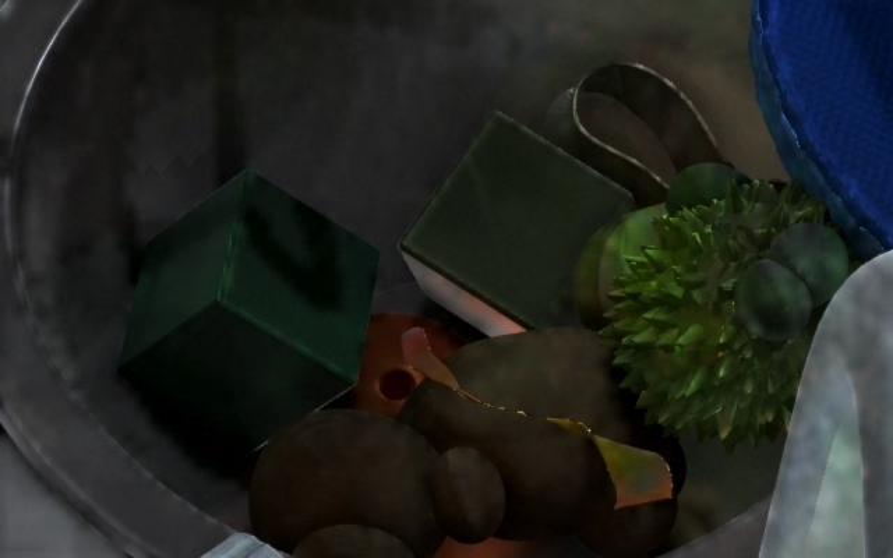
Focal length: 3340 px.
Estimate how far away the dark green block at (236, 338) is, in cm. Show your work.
True size ≈ 4.0 cm
Endpoints: (192, 416), (312, 209)
Apparent size = √((312 − 192)² + (416 − 209)²) = 239 px
Distance from the camera = focal length × true size / apparent size = 3340 × 4.0 / 239 = 55.9 cm
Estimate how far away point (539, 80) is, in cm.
59.5
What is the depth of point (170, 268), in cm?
55.7
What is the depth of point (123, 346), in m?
0.56
